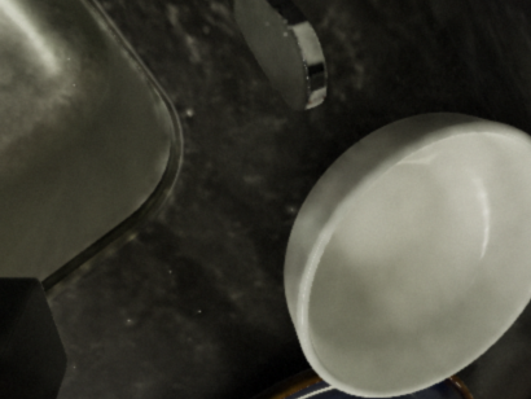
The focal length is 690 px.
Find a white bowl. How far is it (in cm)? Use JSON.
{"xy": [385, 240], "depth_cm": 34.0}
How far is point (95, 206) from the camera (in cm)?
30.6
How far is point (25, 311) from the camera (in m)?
0.096
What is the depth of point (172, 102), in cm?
26.4
